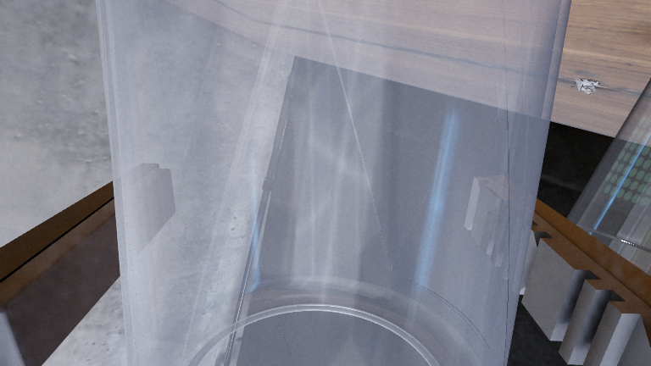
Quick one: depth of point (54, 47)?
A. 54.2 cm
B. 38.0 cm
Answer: A
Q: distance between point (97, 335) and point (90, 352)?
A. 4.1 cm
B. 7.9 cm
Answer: A
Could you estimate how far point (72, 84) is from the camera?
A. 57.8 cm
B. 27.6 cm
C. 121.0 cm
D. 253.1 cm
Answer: A
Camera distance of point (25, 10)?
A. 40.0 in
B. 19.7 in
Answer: B
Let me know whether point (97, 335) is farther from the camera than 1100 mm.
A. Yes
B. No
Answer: B
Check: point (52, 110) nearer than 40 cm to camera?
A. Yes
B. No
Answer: B
